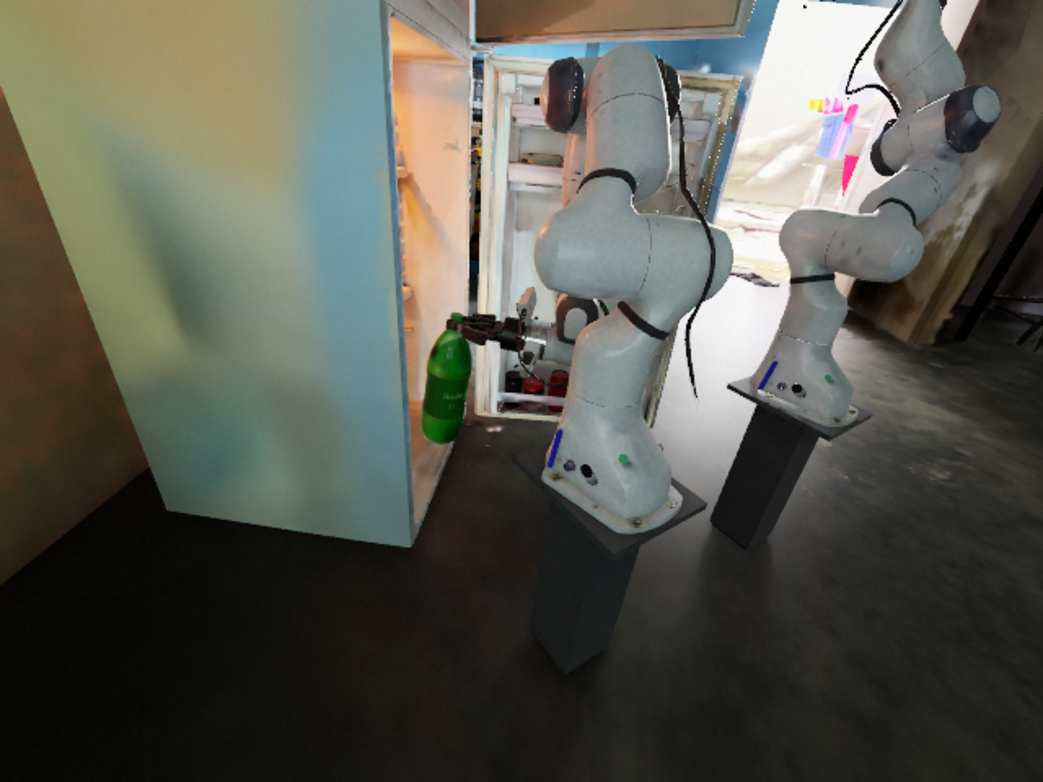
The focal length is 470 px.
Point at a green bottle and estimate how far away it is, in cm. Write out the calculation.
Pixel: (458, 365)
Opposite edges: (425, 383), (467, 390)
Apparent size = √((467 − 425)² + (390 − 383)²) = 43 px
True size ≈ 10.1 cm
Distance from the camera = focal length × true size / apparent size = 470 × 10.1 / 43 = 110.4 cm
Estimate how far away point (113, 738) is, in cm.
71.8
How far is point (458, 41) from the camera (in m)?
0.974
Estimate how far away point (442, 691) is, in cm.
82.5
